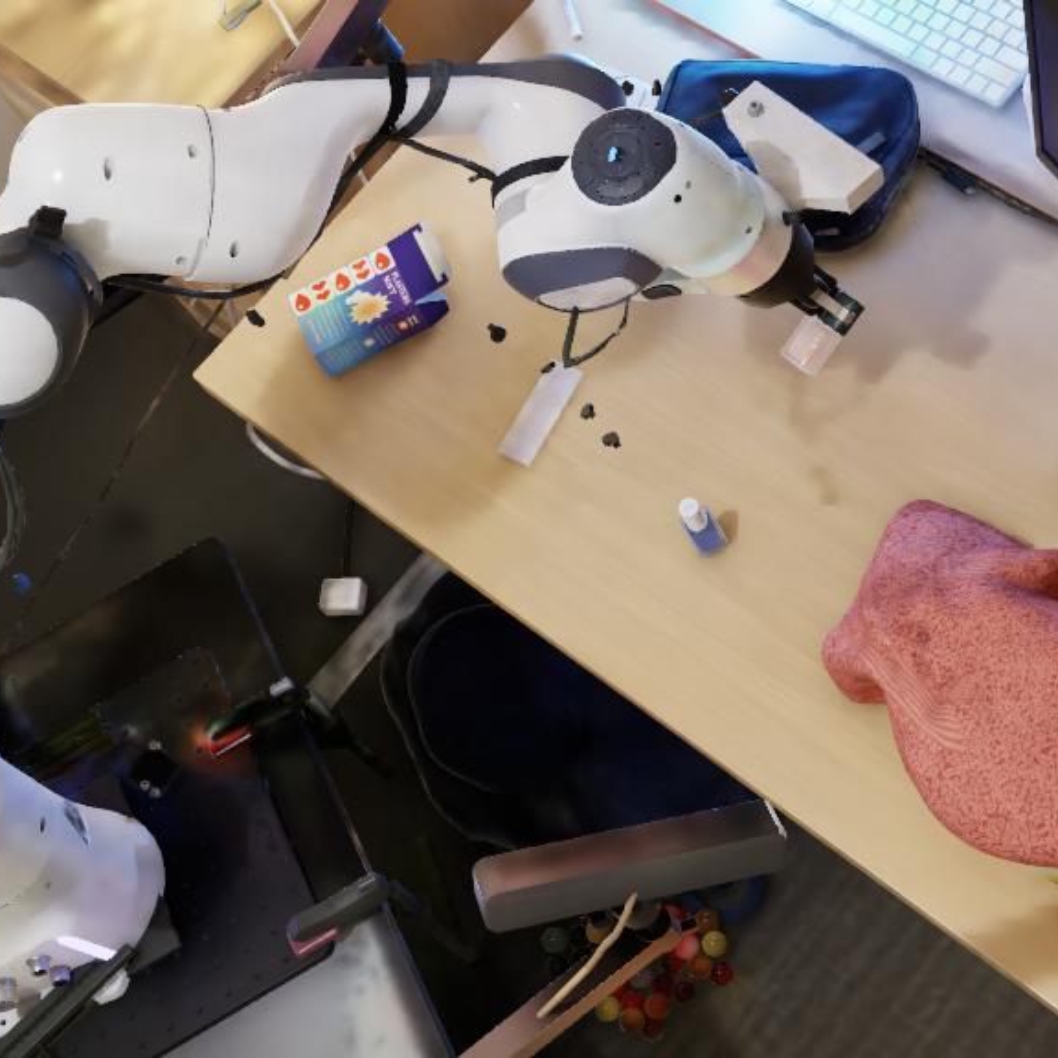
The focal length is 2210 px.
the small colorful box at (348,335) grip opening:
0.09 meters
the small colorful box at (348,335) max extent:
0.15 meters
